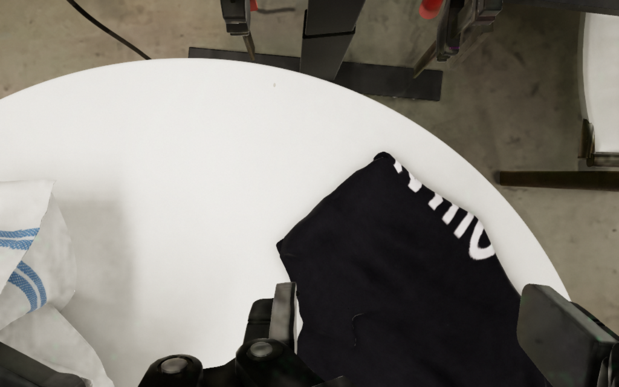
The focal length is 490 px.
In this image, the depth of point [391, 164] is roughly 49.2cm.
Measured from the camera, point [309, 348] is 50.9cm away.
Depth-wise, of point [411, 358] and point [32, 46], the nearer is point [411, 358].
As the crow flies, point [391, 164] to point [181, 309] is 26.5cm.
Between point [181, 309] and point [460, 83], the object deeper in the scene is point [460, 83].
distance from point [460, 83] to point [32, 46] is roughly 104.9cm
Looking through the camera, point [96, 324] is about 51.1cm away.
